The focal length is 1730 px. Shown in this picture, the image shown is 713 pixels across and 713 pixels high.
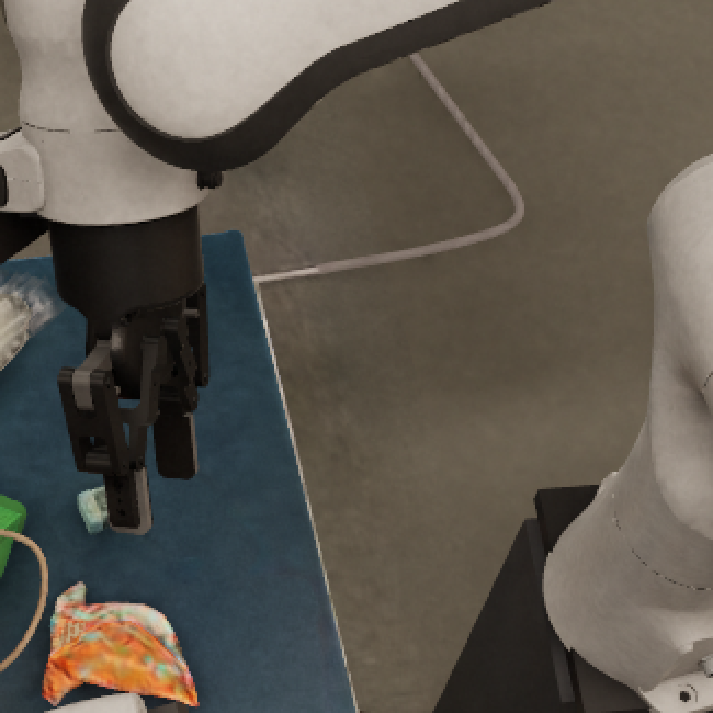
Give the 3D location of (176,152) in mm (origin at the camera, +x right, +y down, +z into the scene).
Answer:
(-74, -84, 716)

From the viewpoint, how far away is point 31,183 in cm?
82.9

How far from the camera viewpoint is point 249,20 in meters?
0.679

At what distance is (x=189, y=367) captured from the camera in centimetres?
91.8

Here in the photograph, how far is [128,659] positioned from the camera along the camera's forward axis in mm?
1123

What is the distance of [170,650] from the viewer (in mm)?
1143

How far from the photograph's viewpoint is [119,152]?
2.655 ft

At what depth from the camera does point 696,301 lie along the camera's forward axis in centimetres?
92.8

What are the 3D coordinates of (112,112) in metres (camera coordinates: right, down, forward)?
(-0.101, -0.101, 0.720)

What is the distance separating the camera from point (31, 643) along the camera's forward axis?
3.814 feet

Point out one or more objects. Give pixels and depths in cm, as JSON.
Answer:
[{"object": "orange packet", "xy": [128, 654], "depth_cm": 112.4}]
